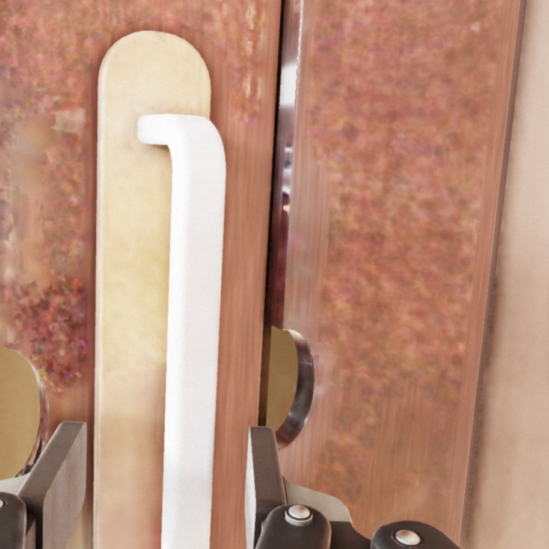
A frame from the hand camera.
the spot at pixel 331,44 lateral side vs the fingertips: right
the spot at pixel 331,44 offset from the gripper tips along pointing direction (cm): 4
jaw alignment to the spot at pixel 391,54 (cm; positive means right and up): [7, 11]
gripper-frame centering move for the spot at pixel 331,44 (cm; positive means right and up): [5, 11]
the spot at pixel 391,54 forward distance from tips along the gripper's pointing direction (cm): 5
